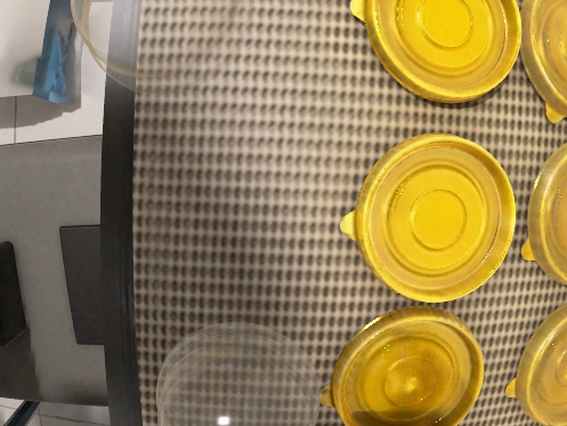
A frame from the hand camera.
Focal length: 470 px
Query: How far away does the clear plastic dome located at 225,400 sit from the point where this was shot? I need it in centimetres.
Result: 14.8 centimetres
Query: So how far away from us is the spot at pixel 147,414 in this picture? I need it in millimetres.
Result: 192 millimetres
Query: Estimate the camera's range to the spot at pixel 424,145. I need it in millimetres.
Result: 174 millimetres
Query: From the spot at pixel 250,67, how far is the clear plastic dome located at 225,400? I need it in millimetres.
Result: 123 millimetres
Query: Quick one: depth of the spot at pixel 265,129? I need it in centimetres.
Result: 17.8 centimetres
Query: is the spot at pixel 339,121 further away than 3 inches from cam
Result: Yes
